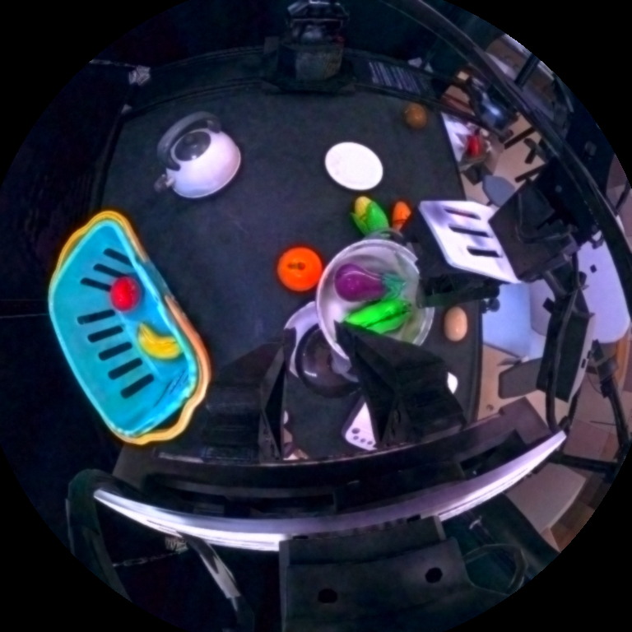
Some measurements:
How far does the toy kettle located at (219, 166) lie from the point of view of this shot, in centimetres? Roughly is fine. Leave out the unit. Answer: 27
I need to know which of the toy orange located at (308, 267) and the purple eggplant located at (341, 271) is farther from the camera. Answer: toy orange
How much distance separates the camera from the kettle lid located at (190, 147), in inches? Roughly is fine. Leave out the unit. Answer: 9
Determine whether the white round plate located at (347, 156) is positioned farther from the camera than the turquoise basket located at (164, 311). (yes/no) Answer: yes
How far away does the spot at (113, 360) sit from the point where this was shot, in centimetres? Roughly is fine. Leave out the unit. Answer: 25
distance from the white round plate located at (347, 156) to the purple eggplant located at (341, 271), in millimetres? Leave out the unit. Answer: 261
